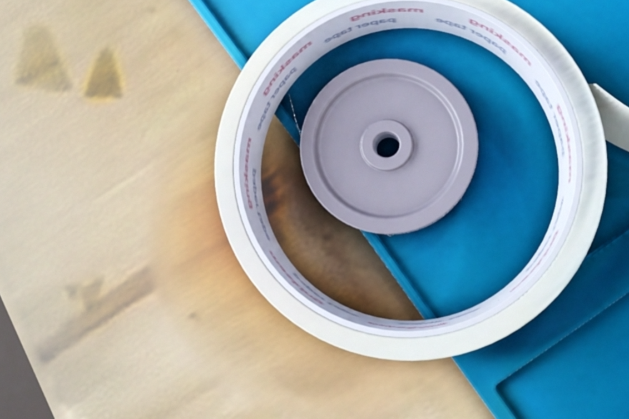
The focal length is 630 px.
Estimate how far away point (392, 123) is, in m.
0.17
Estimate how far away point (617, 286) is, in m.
0.16
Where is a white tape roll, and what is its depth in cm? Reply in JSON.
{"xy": [252, 115], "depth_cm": 16.8}
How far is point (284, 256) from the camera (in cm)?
17.6
